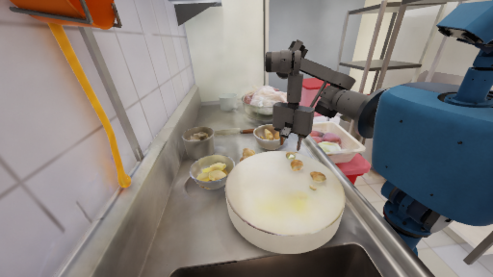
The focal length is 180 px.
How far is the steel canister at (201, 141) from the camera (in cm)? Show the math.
Real size ~ 13.9 cm
Opposite edges: (185, 146), (213, 138)
Size in pixels = sqrt((213 - 185)**2 + (146 - 138)**2) = 29 px
Depth = focal length * real size / size in pixels = 180 * 13.9 / 29 = 86.3 cm
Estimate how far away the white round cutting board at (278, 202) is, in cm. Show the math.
Real size ~ 33.8 cm
Opposite edges: (227, 202), (344, 202)
Size in pixels = 344 - 227 = 117 px
Depth = focal length * real size / size in pixels = 180 * 33.8 / 117 = 52.0 cm
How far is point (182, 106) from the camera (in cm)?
105.0
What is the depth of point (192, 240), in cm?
51.4
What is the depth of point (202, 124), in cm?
123.2
